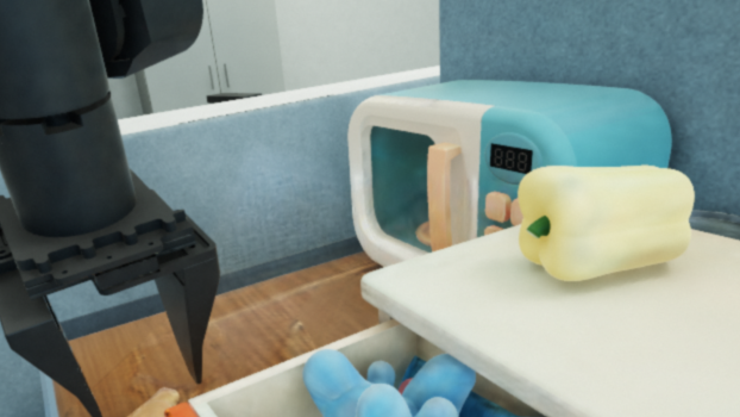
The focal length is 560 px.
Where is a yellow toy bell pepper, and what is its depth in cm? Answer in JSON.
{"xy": [608, 224], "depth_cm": 20.8}
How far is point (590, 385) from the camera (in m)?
0.165
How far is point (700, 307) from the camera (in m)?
0.197
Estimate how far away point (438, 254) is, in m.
0.268
